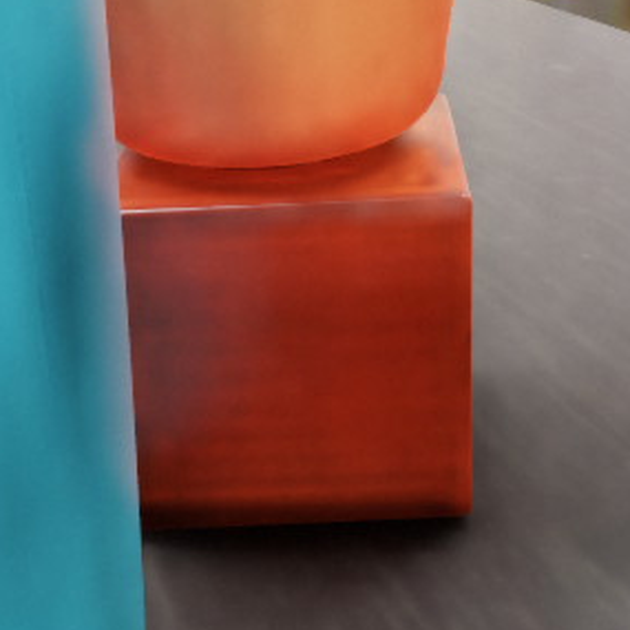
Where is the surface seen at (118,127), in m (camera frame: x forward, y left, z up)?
(0.142, 0.024, 0.023)

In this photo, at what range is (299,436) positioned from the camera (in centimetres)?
14.6

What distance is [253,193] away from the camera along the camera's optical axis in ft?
0.451

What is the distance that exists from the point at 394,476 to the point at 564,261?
0.316 feet

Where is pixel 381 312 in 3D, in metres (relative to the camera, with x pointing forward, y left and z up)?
(0.138, -0.008, 0.000)

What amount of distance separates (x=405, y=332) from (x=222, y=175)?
31 millimetres

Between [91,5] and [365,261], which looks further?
[365,261]

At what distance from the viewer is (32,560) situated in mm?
75

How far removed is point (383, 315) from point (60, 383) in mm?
69

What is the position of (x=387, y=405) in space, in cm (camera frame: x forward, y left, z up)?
(14.4, -0.9, -1.2)

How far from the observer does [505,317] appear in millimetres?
208

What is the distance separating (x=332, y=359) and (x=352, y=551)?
2.7 cm

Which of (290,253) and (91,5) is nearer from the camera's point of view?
(91,5)

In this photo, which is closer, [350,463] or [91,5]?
[91,5]

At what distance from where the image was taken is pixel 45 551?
0.076 metres

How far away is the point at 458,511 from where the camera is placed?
0.150 metres

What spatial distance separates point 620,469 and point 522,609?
0.035m

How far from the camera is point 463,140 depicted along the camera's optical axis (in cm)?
30.9

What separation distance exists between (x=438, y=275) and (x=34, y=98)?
7.6cm

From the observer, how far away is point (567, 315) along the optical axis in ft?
0.679

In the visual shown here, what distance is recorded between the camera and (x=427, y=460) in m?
0.147
